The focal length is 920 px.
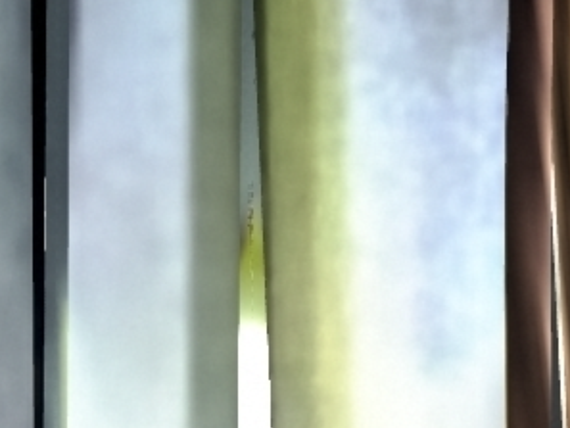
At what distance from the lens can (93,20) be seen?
0.688ft

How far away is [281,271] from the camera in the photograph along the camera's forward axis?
8.34 inches

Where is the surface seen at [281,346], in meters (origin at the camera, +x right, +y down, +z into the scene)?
(-0.001, 0.030, 0.211)

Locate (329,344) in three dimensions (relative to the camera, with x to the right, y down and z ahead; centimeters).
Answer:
(1.0, 3.0, 21.2)

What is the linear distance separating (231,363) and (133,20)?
0.265 ft

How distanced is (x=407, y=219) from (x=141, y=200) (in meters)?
0.061

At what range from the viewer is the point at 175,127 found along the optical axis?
0.691 feet

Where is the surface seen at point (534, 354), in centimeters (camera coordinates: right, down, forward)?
(4.7, 2.7, 17.3)

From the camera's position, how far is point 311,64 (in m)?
0.214

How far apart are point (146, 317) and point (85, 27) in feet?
0.218

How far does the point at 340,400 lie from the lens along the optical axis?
21.2cm

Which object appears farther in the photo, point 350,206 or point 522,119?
point 350,206

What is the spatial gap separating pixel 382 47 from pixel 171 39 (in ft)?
0.161

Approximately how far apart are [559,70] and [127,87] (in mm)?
101

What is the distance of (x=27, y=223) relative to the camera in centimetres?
23.0

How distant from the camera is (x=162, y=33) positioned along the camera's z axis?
8.31 inches

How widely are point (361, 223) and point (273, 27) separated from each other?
50 millimetres

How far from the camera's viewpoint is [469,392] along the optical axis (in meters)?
0.215

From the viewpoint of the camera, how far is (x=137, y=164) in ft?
0.688
